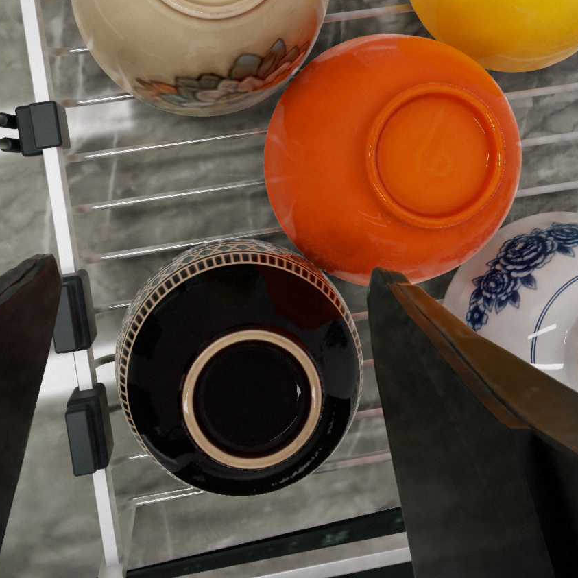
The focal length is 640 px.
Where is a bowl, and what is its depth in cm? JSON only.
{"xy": [366, 110], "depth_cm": 24.9}
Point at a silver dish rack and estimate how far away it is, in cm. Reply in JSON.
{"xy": [33, 140], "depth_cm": 26.2}
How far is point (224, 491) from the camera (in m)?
0.263
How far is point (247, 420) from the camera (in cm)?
24.6
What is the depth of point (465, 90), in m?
0.245
